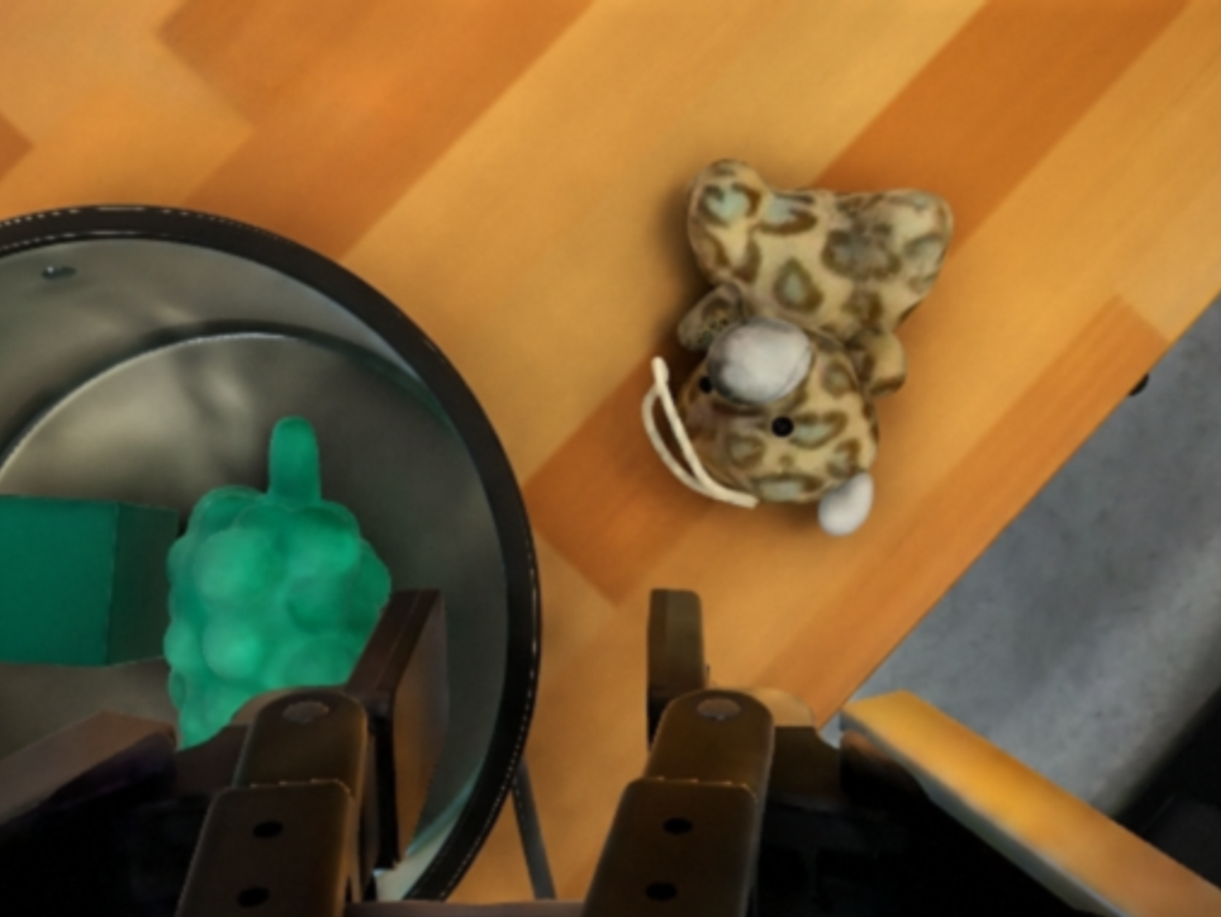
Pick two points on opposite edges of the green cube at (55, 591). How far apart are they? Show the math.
Physical size ≈ 2.9 cm
Opposite edges: (52, 663), (61, 497)
Apparent size = √((61 − 52)² + (663 − 497)²) = 166 px
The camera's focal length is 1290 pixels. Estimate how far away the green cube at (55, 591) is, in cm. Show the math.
Depth = focal length × physical size ÷ apparent size = 1290 × 2.9 ÷ 166 = 22.5 cm
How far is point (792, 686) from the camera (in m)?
0.26
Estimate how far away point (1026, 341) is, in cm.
26.1
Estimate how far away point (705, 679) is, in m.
0.15
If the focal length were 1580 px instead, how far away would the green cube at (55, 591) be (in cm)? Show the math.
Depth = focal length × physical size ÷ apparent size = 1580 × 2.9 ÷ 166 = 27.6 cm
